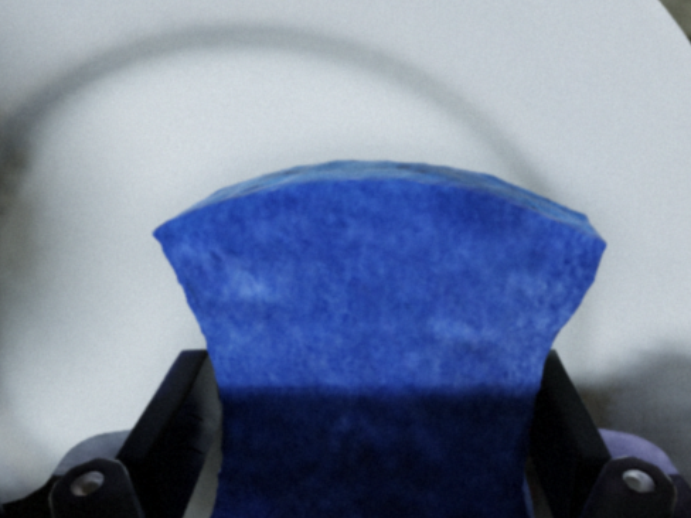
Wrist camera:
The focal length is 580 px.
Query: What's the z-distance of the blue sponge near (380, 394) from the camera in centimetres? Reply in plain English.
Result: In camera coordinates, the blue sponge near (380, 394) has a depth of 12.3 cm.
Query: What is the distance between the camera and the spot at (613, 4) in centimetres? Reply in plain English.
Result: In this image, the depth of the spot at (613, 4) is roughly 9.7 cm.
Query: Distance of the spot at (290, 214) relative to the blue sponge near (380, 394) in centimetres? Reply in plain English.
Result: Between the blue sponge near (380, 394) and the spot at (290, 214), the distance is 4.3 cm.
